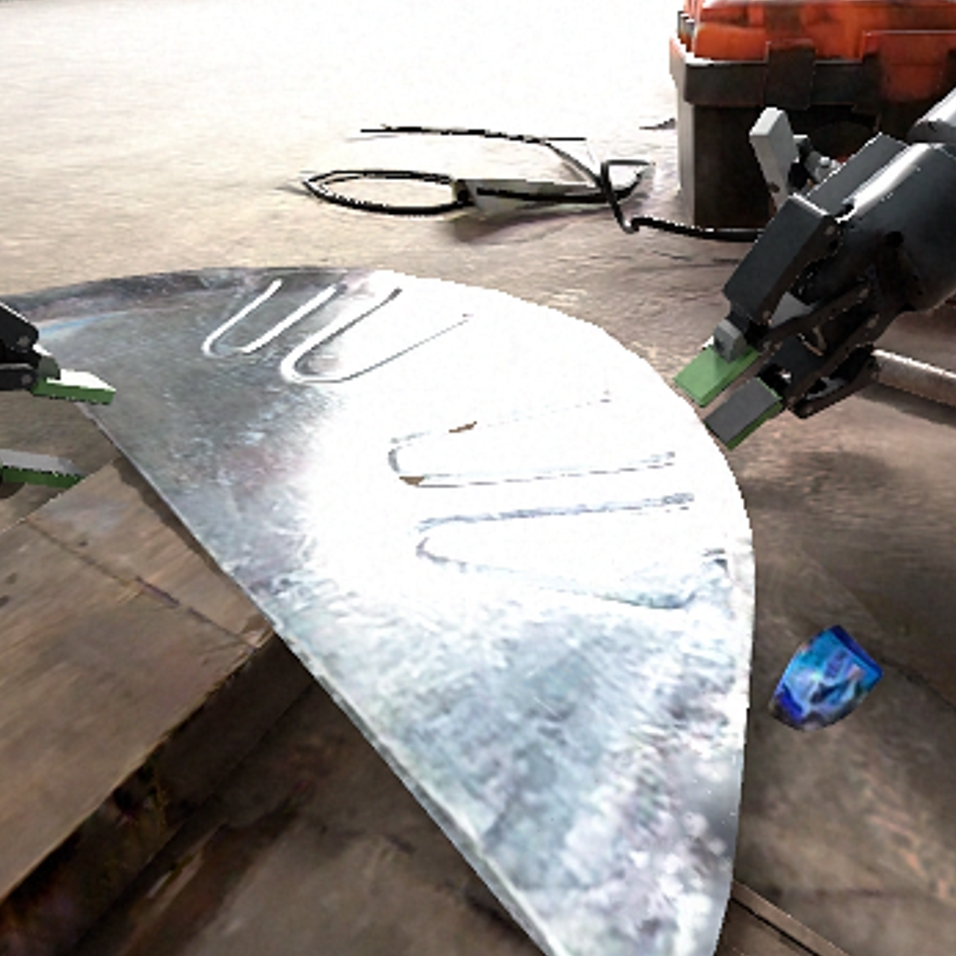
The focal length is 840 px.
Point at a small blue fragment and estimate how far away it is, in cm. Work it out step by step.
Pixel: (836, 662)
Endpoints: (793, 658), (848, 713)
Size in pixels = √((848 - 793)² + (713 - 658)²) = 78 px
Physical size ≈ 3.0 cm
Distance = focal length · physical size / size in pixels = 840 · 3.0 / 78 = 32.3 cm
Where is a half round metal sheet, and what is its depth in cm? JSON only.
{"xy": [472, 635], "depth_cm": 31.9}
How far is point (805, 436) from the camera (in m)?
0.501
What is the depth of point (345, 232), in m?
0.834
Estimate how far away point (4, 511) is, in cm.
44.7
